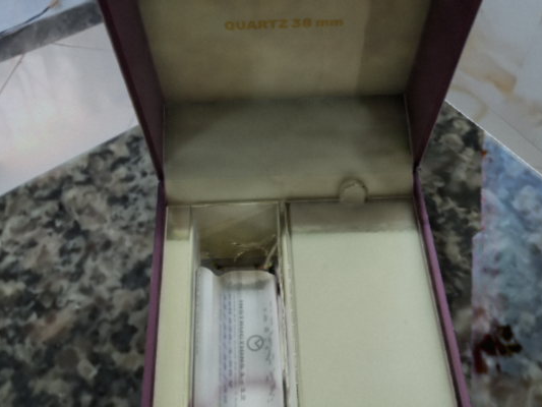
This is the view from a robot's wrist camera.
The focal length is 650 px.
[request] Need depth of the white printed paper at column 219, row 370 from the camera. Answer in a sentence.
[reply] The camera is 25.8 centimeters from the white printed paper at column 219, row 370.
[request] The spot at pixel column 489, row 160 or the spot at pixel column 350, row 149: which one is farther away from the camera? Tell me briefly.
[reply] The spot at pixel column 489, row 160.
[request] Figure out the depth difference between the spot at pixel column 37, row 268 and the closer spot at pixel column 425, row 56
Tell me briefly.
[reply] 6.2 centimeters farther.
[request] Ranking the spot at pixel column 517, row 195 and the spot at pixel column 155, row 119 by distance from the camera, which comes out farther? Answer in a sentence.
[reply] That's the spot at pixel column 517, row 195.
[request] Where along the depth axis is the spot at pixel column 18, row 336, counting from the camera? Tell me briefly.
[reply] 28.4 centimeters or so.
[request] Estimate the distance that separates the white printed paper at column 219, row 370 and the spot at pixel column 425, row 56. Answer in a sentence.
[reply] It's about 14.6 centimeters.
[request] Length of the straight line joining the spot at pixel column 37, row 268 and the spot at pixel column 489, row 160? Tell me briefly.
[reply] Around 23.4 centimeters, point to point.
